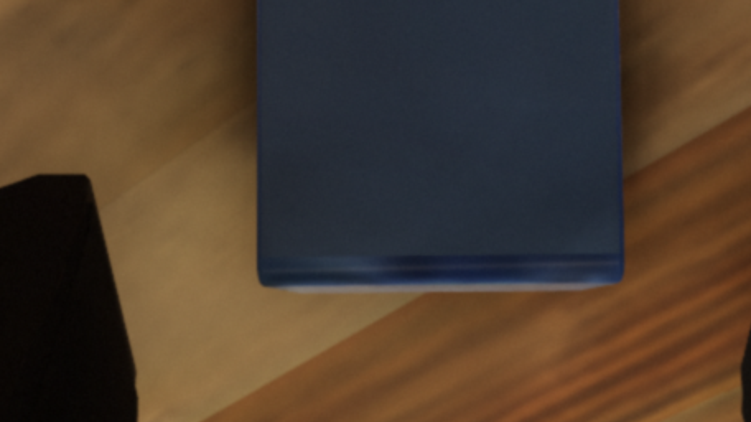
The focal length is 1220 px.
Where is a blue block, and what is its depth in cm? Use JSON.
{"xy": [470, 142], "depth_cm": 9.6}
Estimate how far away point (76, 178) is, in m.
0.084
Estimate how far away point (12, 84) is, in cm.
10.9
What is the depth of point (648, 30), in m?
0.105
